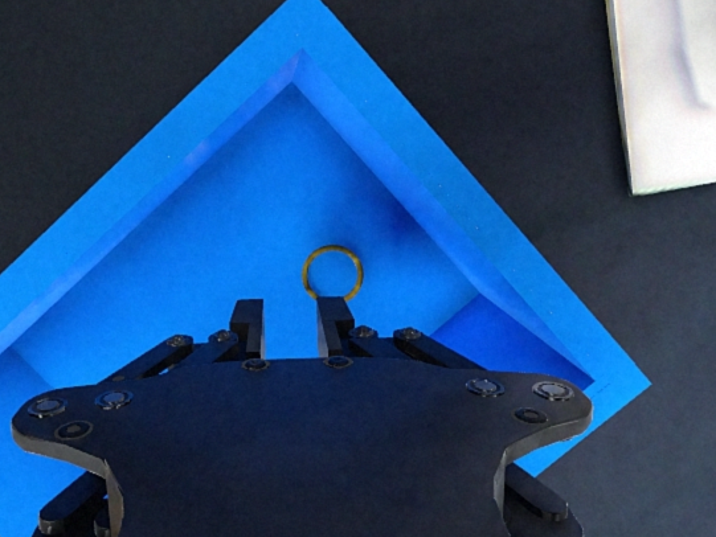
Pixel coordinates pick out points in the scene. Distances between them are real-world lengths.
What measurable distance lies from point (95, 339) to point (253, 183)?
3.01 inches

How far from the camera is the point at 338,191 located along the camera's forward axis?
19.7 centimetres

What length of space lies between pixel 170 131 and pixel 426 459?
7.8 centimetres

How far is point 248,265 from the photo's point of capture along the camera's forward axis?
198 millimetres

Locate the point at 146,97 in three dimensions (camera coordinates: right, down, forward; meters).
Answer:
(-0.070, -0.056, 0.185)

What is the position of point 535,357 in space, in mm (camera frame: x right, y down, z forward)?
(44, 22, 162)

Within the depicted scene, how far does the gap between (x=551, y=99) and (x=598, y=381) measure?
10.3cm

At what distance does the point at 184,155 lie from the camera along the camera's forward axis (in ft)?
0.384

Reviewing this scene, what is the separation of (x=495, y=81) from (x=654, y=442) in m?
0.142

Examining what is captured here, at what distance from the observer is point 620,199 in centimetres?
21.5

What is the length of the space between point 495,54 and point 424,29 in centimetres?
2.5

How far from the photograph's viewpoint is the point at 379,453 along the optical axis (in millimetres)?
82

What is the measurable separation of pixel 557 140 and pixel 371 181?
6.4 cm

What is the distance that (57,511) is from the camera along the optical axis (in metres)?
0.097

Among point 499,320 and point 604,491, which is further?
point 604,491

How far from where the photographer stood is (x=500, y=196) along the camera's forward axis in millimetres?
209

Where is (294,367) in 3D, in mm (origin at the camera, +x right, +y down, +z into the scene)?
(-12, 17, 108)

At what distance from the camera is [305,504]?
7.1cm

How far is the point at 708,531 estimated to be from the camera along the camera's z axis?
0.815 feet
